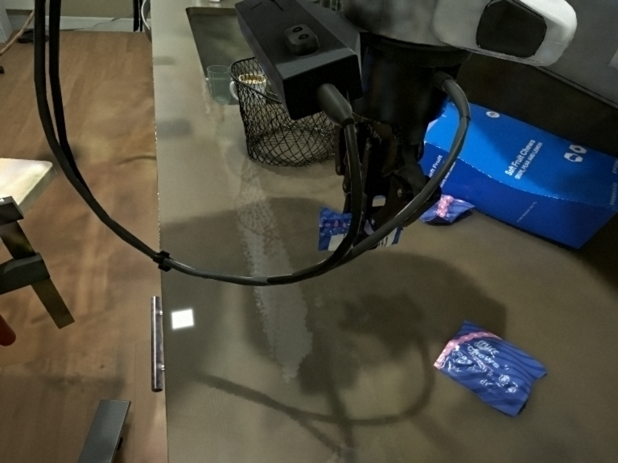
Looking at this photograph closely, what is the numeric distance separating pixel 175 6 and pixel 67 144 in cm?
115.4

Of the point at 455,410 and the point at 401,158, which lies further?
the point at 455,410

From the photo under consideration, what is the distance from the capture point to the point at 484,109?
0.610 metres

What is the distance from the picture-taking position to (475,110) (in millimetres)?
604

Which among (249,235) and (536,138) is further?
(536,138)

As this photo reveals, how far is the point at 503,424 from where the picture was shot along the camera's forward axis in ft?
0.982

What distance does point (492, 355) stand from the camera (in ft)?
1.070

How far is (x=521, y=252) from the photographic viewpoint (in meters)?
0.457

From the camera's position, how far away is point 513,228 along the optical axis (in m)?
0.491

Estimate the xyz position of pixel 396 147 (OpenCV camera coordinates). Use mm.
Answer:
(58, -56, 261)

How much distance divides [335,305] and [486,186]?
0.266 meters

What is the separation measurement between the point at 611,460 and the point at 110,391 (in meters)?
1.272

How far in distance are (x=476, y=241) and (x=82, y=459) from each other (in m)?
1.069

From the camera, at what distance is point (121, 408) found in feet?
3.534

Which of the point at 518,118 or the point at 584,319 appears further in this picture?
the point at 518,118

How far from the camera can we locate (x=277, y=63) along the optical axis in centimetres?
18.3

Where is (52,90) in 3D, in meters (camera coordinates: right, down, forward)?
(-0.138, -0.076, 0.212)

